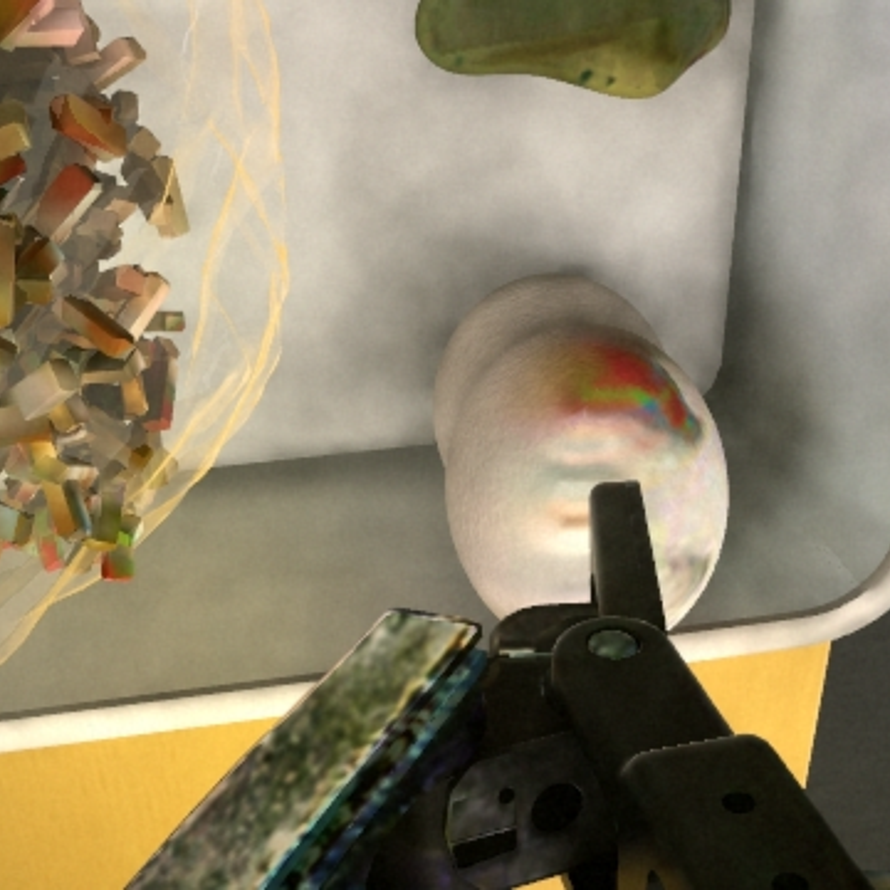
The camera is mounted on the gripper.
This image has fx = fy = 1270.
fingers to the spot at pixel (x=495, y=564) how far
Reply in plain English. Straight-line range from the fingertips to the spot at pixel (x=495, y=564): 0.10 m.
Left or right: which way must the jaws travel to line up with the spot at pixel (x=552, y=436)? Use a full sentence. In this image, the spot at pixel (x=552, y=436) sits on the gripper's left.
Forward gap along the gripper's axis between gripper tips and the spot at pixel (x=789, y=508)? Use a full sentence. The along-axis distance from the fingertips to the spot at pixel (x=789, y=508) works out to 0.13 m.
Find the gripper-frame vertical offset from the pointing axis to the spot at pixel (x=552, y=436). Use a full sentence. The up/down move of the end effector in its own frame that lines it up with the spot at pixel (x=552, y=436) is 0.02 m down.
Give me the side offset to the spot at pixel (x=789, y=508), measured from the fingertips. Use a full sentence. I need to move sideways to line up with the spot at pixel (x=789, y=508), and the move is 0.04 m to the right.
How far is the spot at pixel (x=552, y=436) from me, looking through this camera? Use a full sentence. From the viewpoint of this photo, the spot at pixel (x=552, y=436) is 0.25 m away.
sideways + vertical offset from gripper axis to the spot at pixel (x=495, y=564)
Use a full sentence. The in-plane displacement from the gripper axis to the spot at pixel (x=495, y=564) amounts to 0.04 m to the left and 0.05 m down.
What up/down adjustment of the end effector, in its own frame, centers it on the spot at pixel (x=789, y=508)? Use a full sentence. The up/down offset of the spot at pixel (x=789, y=508) from the tool axis, in the end effector's frame, is 0.06 m down.
